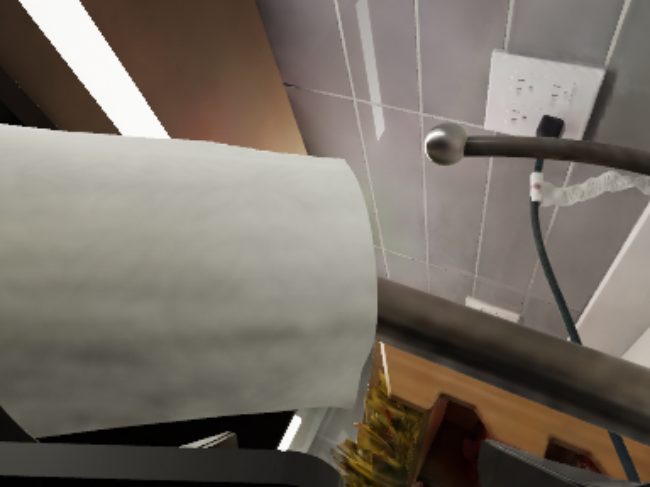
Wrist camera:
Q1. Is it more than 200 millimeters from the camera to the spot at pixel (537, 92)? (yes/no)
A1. Yes

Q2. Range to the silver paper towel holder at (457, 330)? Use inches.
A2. 7.1 inches.

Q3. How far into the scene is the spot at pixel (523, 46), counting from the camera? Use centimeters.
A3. The camera is 52.2 centimeters from the spot at pixel (523, 46).

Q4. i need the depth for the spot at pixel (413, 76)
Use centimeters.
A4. Roughly 63.2 centimeters.

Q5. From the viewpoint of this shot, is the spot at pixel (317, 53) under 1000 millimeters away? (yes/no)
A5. Yes

